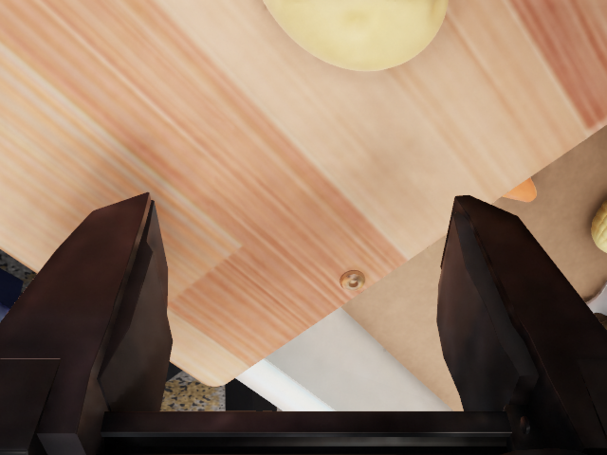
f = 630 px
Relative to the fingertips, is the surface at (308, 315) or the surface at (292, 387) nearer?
Looks like the surface at (308, 315).
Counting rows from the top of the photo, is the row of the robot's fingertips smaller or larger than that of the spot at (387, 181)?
The row number is larger for the robot's fingertips.
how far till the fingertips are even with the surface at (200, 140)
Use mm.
Approx. 47mm.
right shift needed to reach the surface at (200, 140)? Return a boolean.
false
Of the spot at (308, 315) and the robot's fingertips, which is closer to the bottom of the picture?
The spot at (308, 315) is closer to the bottom edge than the robot's fingertips.
